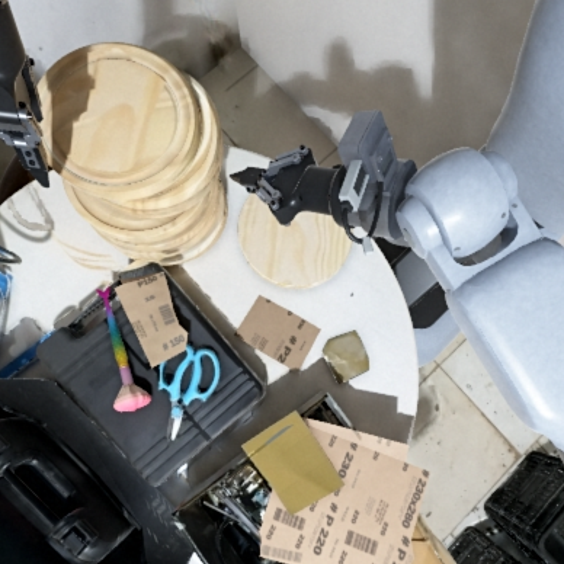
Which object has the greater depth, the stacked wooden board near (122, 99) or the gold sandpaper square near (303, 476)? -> The stacked wooden board
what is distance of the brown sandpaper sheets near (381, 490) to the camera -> 0.426 metres
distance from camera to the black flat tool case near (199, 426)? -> 0.496 metres
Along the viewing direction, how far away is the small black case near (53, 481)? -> 0.412 metres
